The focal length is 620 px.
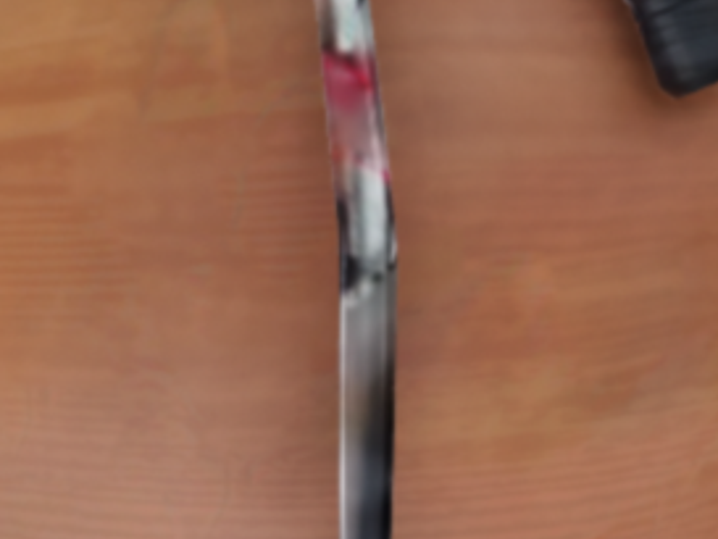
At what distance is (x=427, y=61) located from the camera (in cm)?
15.4

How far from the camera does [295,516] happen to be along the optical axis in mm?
165

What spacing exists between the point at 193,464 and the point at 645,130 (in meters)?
0.15

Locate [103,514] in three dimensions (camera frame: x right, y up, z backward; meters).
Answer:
(-0.074, -0.074, -0.165)

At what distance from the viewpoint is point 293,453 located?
16.3cm

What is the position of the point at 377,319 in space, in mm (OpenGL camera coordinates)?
(4, -10, -120)

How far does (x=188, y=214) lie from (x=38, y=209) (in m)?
0.04

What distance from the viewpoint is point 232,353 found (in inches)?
6.34

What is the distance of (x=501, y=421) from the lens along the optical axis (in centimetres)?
16.3

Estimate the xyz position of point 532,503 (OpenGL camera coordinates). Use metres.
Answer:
(0.049, -0.067, -0.165)

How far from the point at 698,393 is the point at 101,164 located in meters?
0.18

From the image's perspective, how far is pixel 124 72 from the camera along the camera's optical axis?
15.4 centimetres

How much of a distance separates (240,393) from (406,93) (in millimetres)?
90

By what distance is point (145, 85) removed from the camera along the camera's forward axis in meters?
0.15

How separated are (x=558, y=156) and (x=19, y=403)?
0.549ft

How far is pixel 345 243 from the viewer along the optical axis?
0.396 ft

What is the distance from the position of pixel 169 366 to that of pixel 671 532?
157 millimetres

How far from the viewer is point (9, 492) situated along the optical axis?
0.17m
